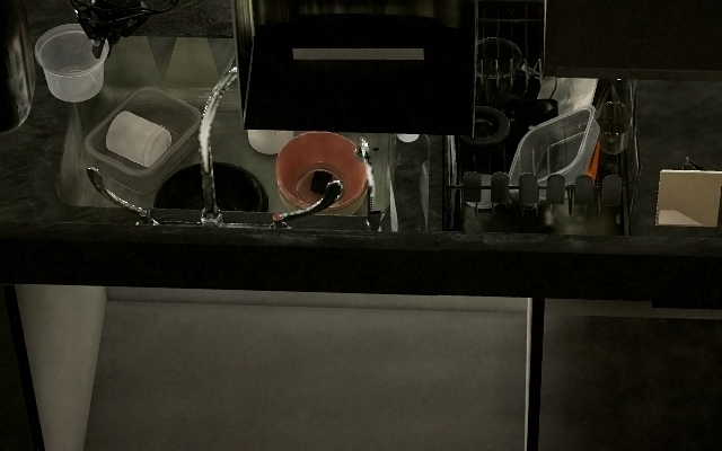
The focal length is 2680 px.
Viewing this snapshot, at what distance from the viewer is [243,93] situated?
3.812 meters

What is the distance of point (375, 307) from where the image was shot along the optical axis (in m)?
4.993

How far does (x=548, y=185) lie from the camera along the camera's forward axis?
3.961m

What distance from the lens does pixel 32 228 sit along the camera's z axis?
3.993m

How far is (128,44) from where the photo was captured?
4431 mm

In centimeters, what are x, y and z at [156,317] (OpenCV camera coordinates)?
(-38.1, 17.1, 498.4)

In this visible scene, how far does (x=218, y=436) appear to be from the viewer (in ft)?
15.738

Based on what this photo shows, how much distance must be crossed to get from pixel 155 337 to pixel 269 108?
1.212 metres

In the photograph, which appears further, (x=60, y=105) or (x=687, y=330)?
(x=687, y=330)

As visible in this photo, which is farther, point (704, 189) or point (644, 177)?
point (644, 177)

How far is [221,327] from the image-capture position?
496.4 centimetres

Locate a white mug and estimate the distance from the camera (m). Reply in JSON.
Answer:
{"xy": [147, 150], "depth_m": 4.356}

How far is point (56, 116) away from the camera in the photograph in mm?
4289

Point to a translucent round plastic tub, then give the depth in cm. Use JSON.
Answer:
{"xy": [71, 69], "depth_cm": 430.0}

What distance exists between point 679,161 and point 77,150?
3.201ft

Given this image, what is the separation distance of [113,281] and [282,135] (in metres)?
0.489

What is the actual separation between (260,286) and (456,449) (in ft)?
2.824

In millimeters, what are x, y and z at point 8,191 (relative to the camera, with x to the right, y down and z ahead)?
(-551, -54, 4183)

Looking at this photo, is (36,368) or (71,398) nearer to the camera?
(36,368)
